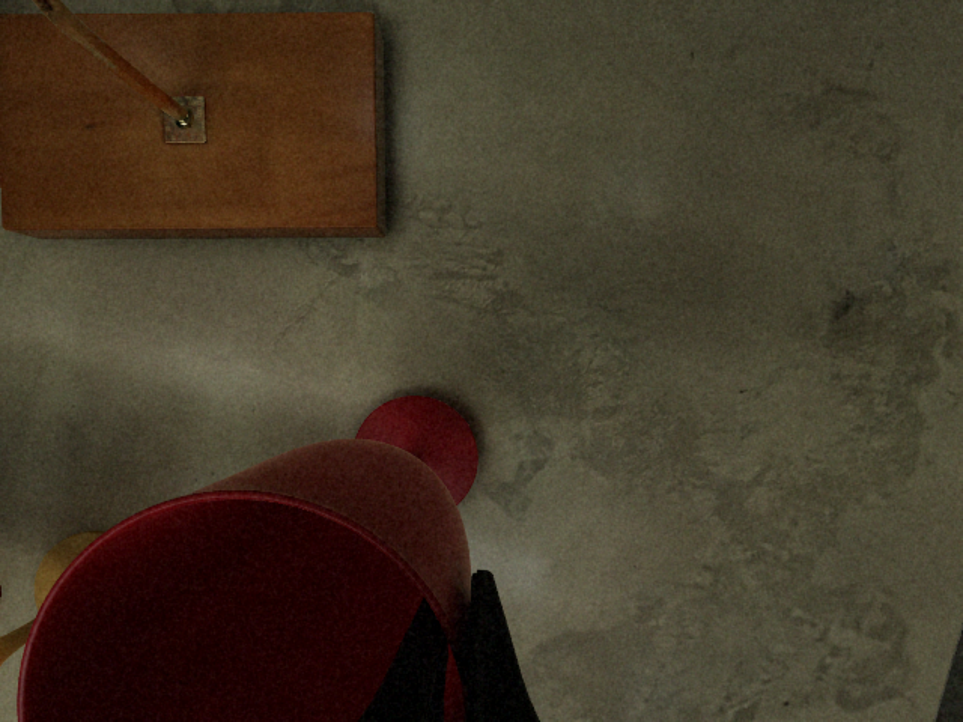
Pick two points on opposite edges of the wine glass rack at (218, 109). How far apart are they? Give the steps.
Actual size ≈ 12.3 cm
Edges: (193, 13), (193, 239)
Apparent size = 239 - 13 = 226 px
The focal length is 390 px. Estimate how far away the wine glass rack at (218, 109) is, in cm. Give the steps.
Distance = focal length · actual size / apparent size = 390 · 12.3 / 226 = 21.2 cm
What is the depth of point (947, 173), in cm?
24.4
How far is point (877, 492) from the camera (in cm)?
24.8
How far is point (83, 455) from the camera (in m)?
0.246
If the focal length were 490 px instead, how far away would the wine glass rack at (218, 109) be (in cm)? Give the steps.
Distance = focal length · actual size / apparent size = 490 · 12.3 / 226 = 26.7 cm
